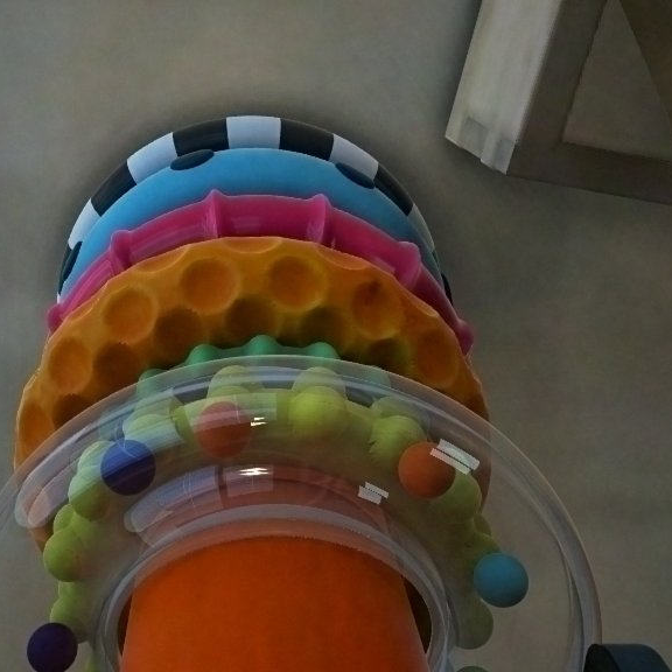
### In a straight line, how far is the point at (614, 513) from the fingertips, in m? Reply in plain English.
Distance is 0.204 metres.

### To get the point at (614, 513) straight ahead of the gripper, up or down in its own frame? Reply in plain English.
Move the gripper down.

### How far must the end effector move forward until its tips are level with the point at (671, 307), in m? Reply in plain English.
0.138 metres more.

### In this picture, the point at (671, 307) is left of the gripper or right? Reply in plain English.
That's right.

